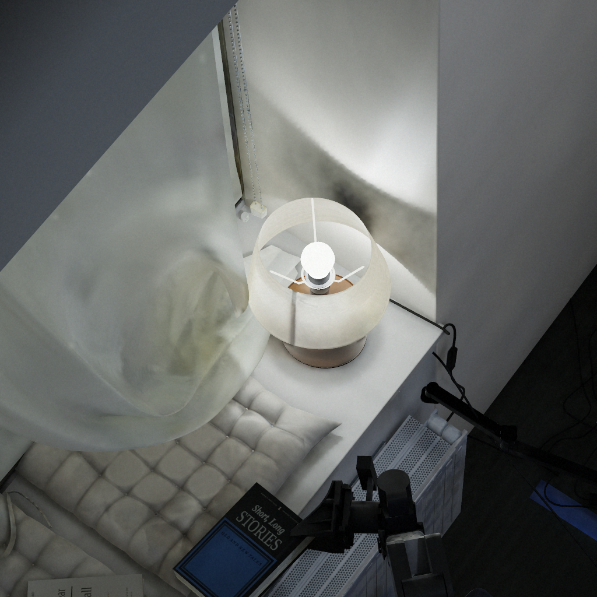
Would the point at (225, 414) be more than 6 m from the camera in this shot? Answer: no
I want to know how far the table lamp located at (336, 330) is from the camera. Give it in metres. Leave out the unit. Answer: 4.08
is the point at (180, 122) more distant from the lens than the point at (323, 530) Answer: no
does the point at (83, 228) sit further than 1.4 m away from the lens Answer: yes
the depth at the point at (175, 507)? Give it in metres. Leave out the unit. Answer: 4.14
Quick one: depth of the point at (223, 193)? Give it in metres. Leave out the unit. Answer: 3.69
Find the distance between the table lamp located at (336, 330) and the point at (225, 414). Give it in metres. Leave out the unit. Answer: 0.28
